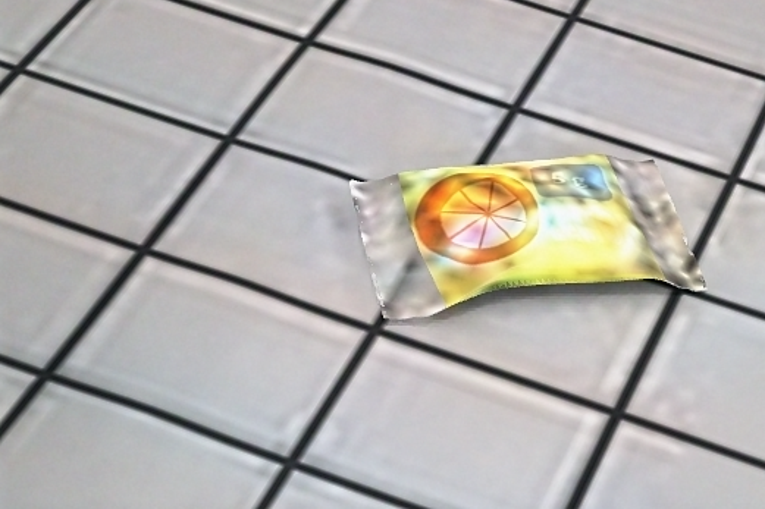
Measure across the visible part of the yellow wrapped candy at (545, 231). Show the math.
Actual size ≈ 6.4 cm
Opposite edges: (365, 249), (679, 218)
Size in the image = √((679 - 365)² + (249 - 218)²) = 316 px
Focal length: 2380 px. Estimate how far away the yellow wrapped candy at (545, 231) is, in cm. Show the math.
Distance from the camera = focal length × actual size / size in the image = 2380 × 6.4 / 316 = 48.2 cm
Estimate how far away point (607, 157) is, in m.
0.482
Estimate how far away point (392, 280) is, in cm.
44.9
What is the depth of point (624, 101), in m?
0.503
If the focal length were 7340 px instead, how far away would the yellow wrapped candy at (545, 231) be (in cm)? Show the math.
Distance from the camera = focal length × actual size / size in the image = 7340 × 6.4 / 316 = 148.7 cm
